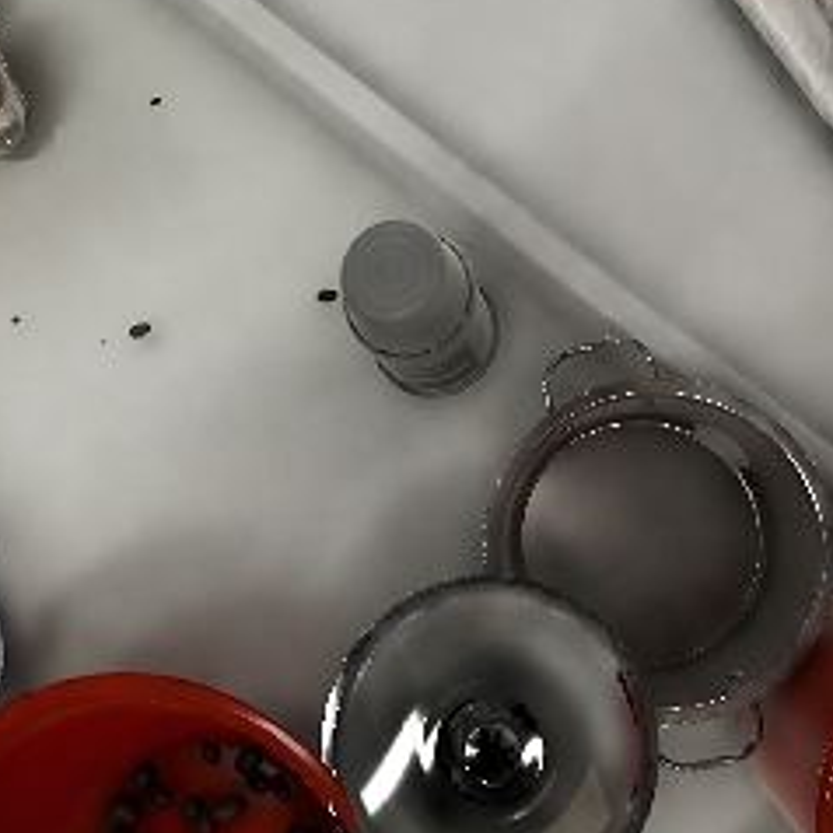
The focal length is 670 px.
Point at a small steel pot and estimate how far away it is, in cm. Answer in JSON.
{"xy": [768, 575], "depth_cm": 22.1}
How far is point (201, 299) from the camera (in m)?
0.254
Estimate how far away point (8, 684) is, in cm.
25.8
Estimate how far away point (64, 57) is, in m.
0.266
